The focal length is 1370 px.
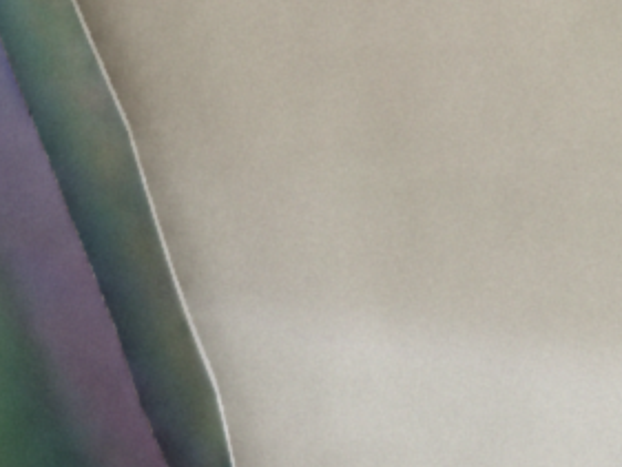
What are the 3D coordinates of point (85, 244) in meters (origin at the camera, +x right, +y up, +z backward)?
(-0.013, -0.001, -0.079)

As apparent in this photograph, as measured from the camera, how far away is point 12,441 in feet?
0.266

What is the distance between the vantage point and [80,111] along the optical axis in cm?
7.7

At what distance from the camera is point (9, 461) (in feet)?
0.267

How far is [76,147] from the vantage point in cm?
7.7

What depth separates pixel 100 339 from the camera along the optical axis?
0.264 feet

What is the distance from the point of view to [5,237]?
3.04 inches

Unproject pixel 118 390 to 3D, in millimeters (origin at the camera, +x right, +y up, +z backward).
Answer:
(-11, -9, -82)

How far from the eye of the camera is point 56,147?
0.254 feet

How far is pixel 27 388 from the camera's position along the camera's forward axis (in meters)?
0.080

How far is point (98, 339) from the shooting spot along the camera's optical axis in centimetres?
8.0

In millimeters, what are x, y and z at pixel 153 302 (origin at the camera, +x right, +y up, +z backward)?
(-9, -4, -81)
